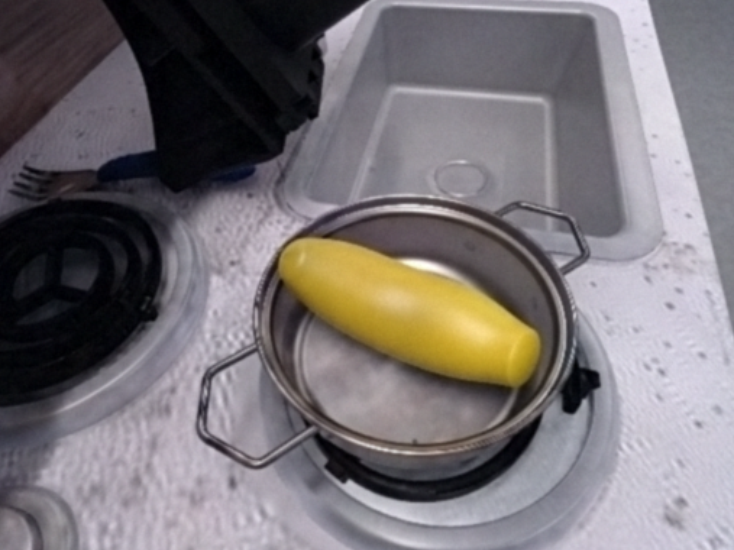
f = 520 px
Query: Estimate the distance between the camera and the yellow banana near <377, 314>.
Result: 0.164 m
Query: Compute the depth of pixel <721, 378> in camera coordinates.
Result: 0.200 m
Query: How far does pixel <647, 336> sit from the yellow banana near <377, 314>?
Result: 0.119 m
Query: Along the viewing direction, how far away is pixel <647, 336>?
Result: 0.212 m
Query: Need depth of pixel <191, 423> from the camera.
Result: 0.190 m
